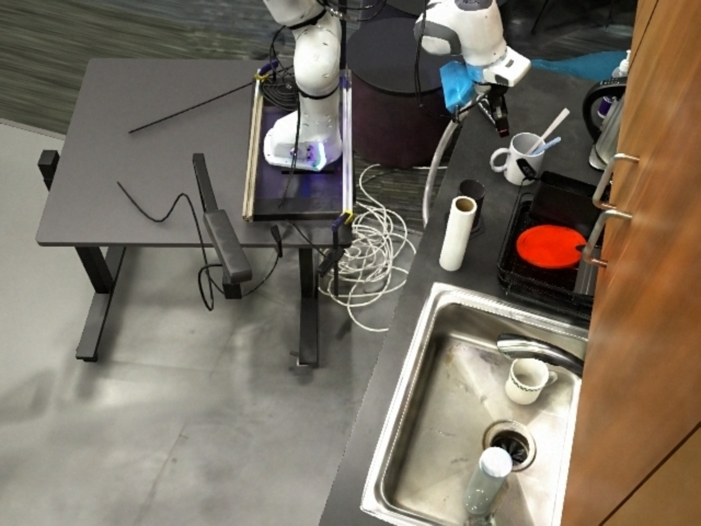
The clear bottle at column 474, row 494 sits 1.33 m from the camera.
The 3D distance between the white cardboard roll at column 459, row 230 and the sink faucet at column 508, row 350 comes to 0.32 m.
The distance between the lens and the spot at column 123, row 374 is 2.41 m.
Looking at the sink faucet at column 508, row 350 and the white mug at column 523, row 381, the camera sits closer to the sink faucet.
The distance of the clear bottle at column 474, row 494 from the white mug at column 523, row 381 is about 0.34 m.
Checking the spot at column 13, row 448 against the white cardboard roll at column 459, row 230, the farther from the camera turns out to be the spot at column 13, row 448.
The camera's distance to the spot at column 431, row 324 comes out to 1.54 m.
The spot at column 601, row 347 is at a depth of 0.82 m.
